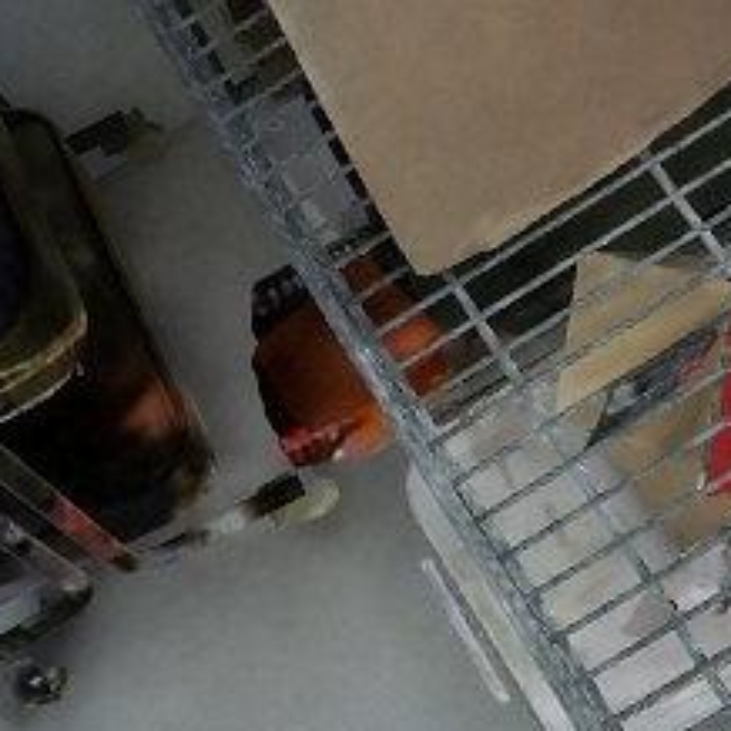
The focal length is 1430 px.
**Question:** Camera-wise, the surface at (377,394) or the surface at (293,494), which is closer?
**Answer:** The surface at (377,394)

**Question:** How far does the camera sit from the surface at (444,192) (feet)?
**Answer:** 2.0ft

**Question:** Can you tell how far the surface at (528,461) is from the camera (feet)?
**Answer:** 3.4ft

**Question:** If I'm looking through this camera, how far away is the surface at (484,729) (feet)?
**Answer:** 4.2ft

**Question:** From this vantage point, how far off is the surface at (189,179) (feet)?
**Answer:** 5.1ft

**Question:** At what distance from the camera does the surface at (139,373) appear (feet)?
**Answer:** 4.2ft

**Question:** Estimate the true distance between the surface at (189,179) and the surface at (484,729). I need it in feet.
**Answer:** 2.2ft

